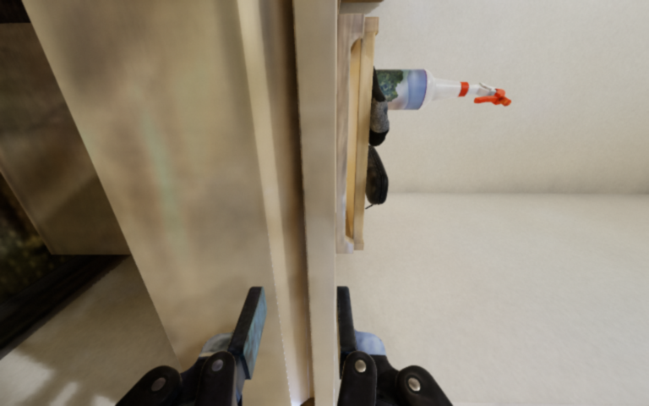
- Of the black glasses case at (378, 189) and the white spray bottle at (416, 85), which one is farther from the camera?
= white spray bottle
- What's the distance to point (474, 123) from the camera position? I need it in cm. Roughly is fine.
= 90
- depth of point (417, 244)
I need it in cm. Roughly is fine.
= 67
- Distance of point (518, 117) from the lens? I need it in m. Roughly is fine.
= 0.89
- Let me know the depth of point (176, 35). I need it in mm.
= 103
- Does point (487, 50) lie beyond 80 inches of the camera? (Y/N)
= N
